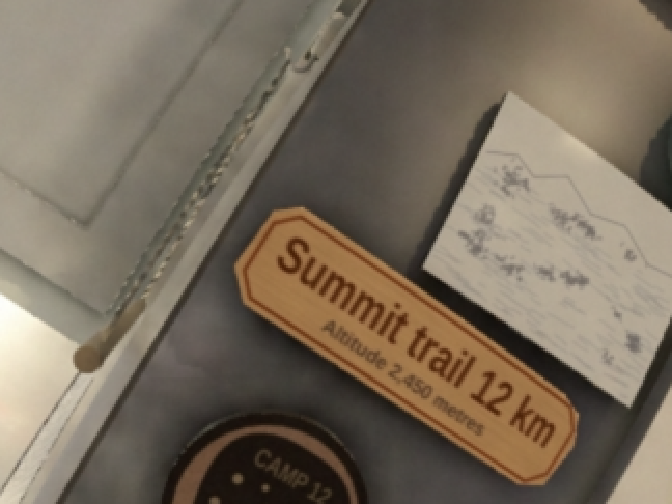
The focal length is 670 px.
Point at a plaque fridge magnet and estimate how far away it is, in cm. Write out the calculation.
Pixel: (455, 380)
Opposite edges: (378, 393), (438, 303)
Span in pixels = sqrt((438 - 378)^2 + (393 - 303)^2) = 108 px
Real span ≈ 3.0 cm
Depth = focal length * real span / span in pixels = 670 * 3.0 / 108 = 18.6 cm
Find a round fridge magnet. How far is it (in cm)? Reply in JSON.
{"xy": [235, 484], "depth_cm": 18.0}
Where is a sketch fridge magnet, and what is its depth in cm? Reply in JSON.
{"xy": [511, 235], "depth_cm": 18.4}
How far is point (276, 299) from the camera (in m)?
0.180
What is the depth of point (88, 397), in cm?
91.6
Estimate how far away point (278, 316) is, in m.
0.180
